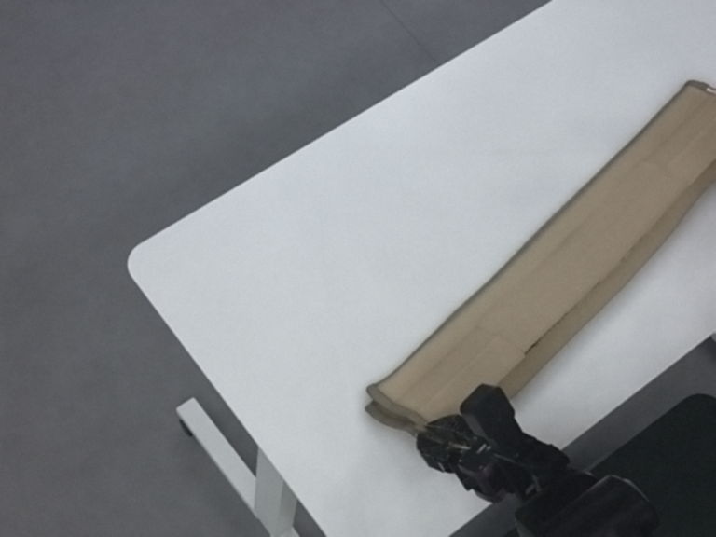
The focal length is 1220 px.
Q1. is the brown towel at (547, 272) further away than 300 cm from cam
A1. No

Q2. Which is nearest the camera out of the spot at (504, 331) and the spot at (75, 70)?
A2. spot at (504, 331)

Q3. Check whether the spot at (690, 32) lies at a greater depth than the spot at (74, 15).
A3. No

